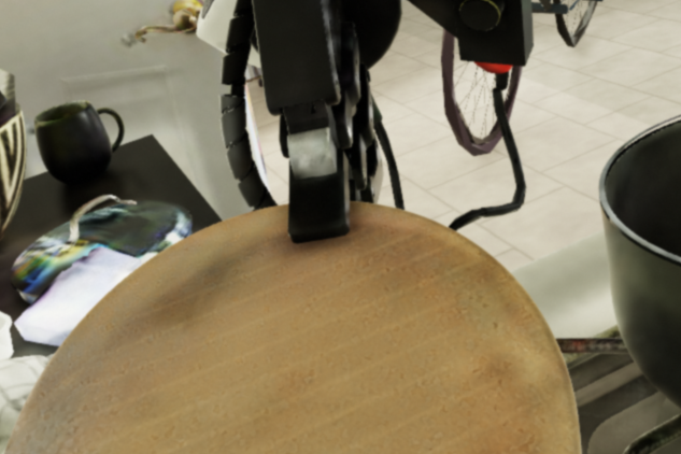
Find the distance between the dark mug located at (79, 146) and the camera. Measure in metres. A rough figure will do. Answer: 1.3 meters.
